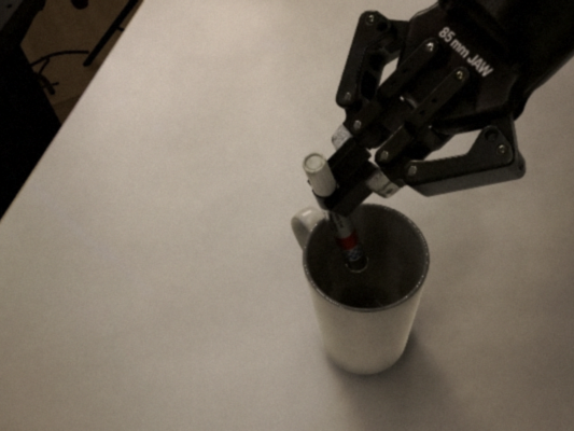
Tell me if the spot at pixel (27, 137) is farther away than the spot at pixel (163, 216). Return a boolean.
True
Given the spot at pixel (450, 43) and the spot at pixel (414, 270), return the one farther from the camera.
The spot at pixel (414, 270).
the depth at the spot at pixel (531, 372)?
52.6 cm.
The spot at pixel (390, 141) — depth?
36.7 cm.
What is the depth value of the spot at pixel (301, 203)?
63.3 cm.
How far does the spot at pixel (531, 372) sit from the spot at pixel (301, 203)?
24.8 cm.
